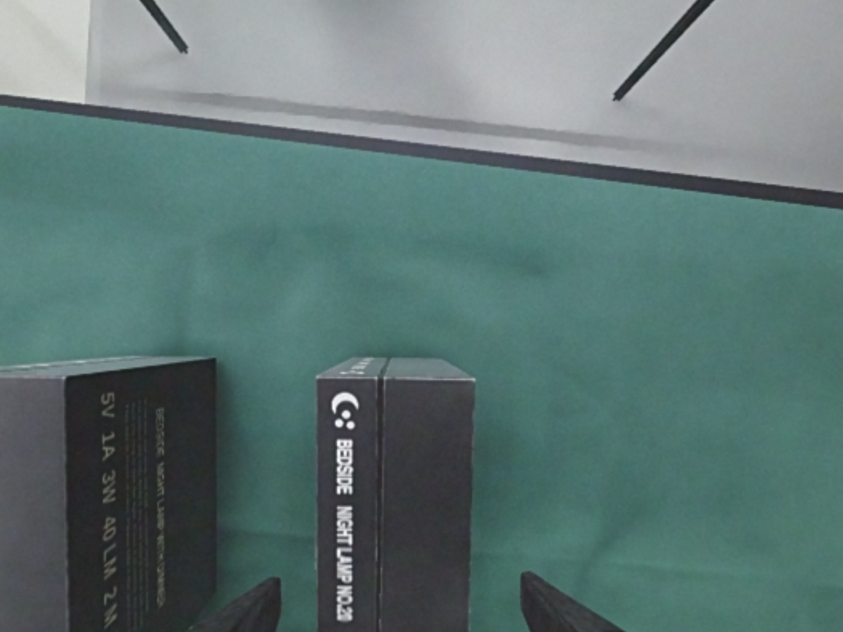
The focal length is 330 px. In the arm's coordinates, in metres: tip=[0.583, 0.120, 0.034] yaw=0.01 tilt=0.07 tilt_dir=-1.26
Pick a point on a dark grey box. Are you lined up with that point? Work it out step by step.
Dark grey box: at (411, 421)
Where the gripper would land: (402, 592)
Offset right in the picture: about 0.004 m
Offset up in the picture: about 0.058 m
Picture right, in the arm's axes = (cos(yaw), sin(yaw)) = (cos(0.01), sin(0.01)) = (1.000, 0.010)
Picture up, in the arm's axes = (-sin(yaw), cos(yaw)) = (-0.010, 1.000)
Move = offset right * picture right + offset up * picture up = 0.004 * (1.000, 0.010) + 0.058 * (-0.010, 1.000) = (0.003, 0.058) m
Goal = tip + move = (0.583, 0.120) + (0.003, 0.058) = (0.586, 0.178) m
Length of the move = sqrt(0.003^2 + 0.058^2) = 0.058 m
Lined up (within 0.02 m)? 0.058 >= 0.02, so no
